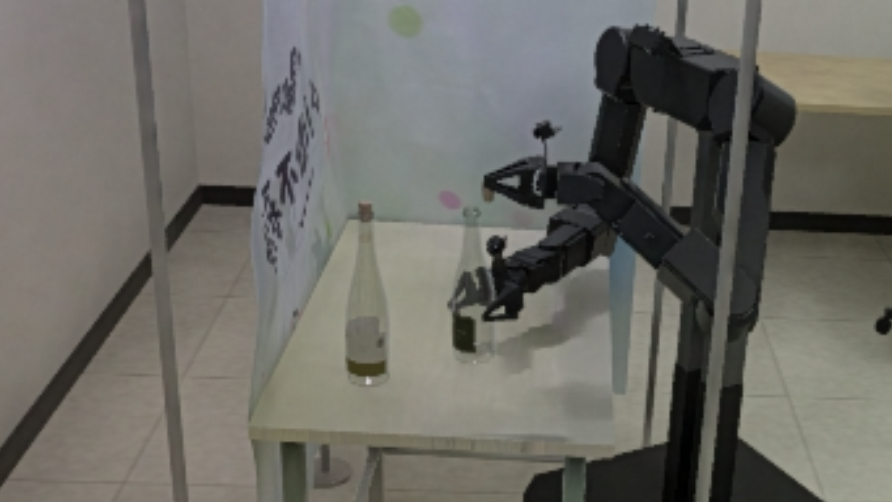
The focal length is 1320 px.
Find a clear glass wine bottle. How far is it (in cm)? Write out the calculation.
Position in the image: (367, 349)
Opposite edges: (367, 214), (367, 386)
Size in the image = 386 - 214 = 172 px
True size ~ 30.6 cm
Depth = focal length * true size / size in the image = 1320 * 30.6 / 172 = 234.8 cm
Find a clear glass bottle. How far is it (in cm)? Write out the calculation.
Position in the image: (482, 349)
Opposite edges: (468, 207), (475, 363)
Size in the image = sqrt((475 - 468)**2 + (363 - 207)**2) = 156 px
True size ~ 28.9 cm
Depth = focal length * true size / size in the image = 1320 * 28.9 / 156 = 244.5 cm
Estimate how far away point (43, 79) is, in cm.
349.9
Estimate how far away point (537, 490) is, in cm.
298.9
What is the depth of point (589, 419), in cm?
225.8
